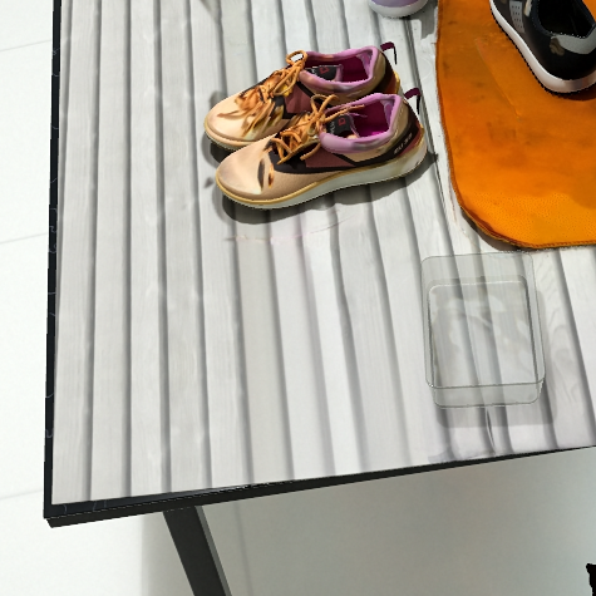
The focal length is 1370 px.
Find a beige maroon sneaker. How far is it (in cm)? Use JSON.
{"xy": [269, 167], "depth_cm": 160.6}
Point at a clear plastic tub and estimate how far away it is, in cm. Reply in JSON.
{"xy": [472, 294], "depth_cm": 150.6}
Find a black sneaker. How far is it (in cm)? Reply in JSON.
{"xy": [574, 48], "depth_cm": 163.3}
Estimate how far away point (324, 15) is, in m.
1.85
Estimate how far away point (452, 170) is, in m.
1.62
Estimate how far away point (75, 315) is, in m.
1.57
